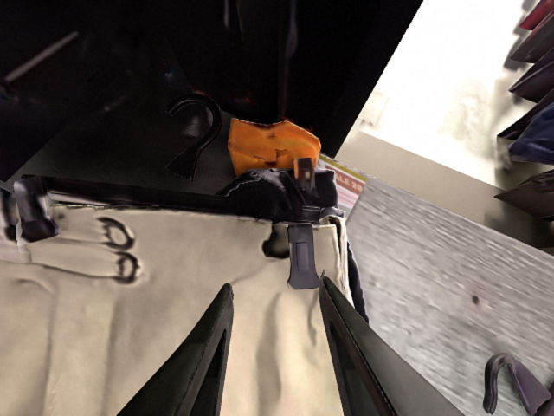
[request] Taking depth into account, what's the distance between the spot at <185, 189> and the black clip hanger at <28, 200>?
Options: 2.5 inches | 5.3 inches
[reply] 5.3 inches
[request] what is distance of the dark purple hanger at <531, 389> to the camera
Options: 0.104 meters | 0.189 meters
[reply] 0.189 meters
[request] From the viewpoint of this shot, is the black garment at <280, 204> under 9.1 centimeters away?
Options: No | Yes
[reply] No
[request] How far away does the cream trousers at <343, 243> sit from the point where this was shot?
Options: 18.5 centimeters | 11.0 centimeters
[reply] 18.5 centimeters
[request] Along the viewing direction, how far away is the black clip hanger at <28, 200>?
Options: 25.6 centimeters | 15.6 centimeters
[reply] 15.6 centimeters
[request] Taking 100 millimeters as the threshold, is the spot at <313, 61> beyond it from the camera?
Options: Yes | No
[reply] Yes
